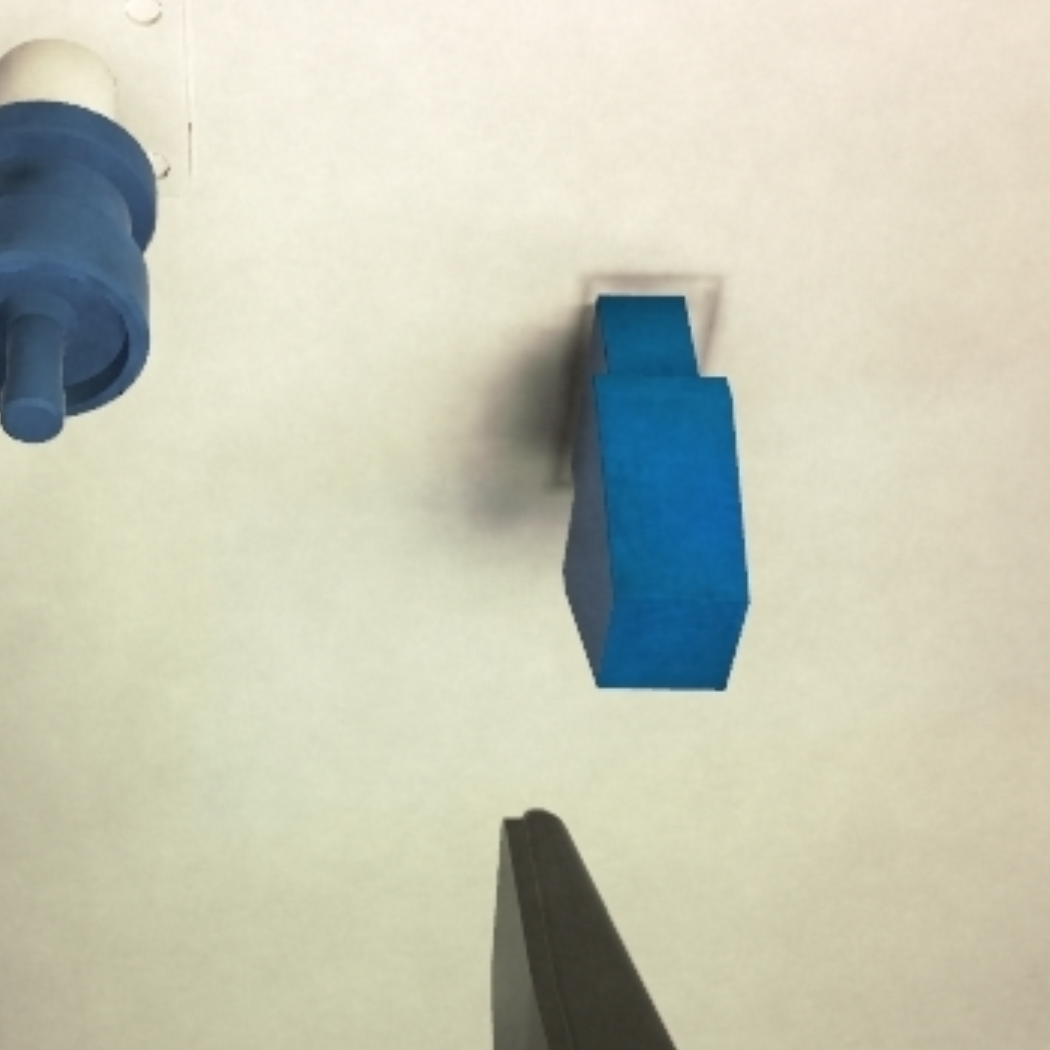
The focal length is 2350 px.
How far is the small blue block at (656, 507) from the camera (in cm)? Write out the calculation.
Actual size ≈ 2.9 cm
Opposite edges: (656, 296), (656, 691)
Apparent size = 691 - 296 = 395 px
Depth = focal length * actual size / apparent size = 2350 * 2.9 / 395 = 17.3 cm
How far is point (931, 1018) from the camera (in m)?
0.245
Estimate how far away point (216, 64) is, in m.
0.154
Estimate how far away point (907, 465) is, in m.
0.183
